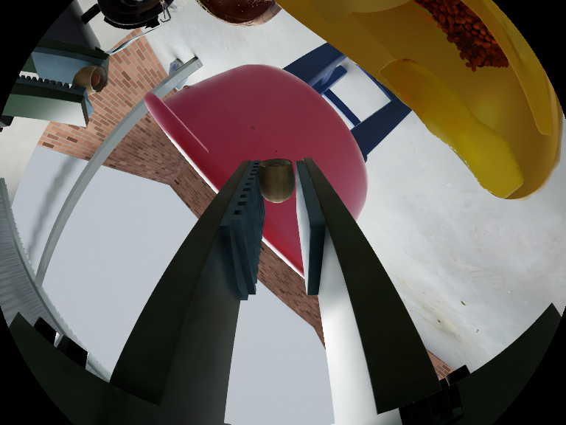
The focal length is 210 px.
From the viewpoint of this photo, point (488, 184) is 11.7 cm away.
Measured from the camera, the farther of point (270, 180) and point (166, 101) is point (166, 101).
The estimated depth of point (219, 94) from the camera is 16.2 cm.
